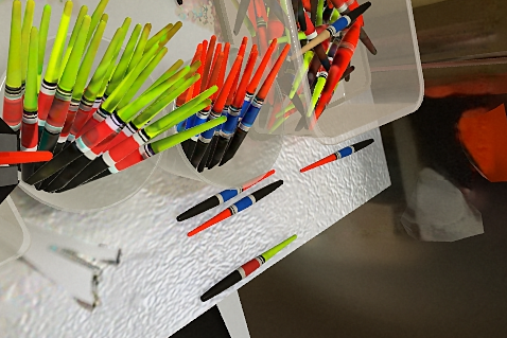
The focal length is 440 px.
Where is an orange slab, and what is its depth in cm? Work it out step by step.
Pixel: (492, 159)
Edges: (480, 115), (495, 182)
Span in pixels = √((495 - 480)² + (182 - 115)²) = 69 px
True span ≈ 9.7 cm
Depth = focal length · true span / span in pixels = 440 · 9.7 / 69 = 61.9 cm
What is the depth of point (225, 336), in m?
1.03
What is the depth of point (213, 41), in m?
0.30
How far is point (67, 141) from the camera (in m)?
0.28
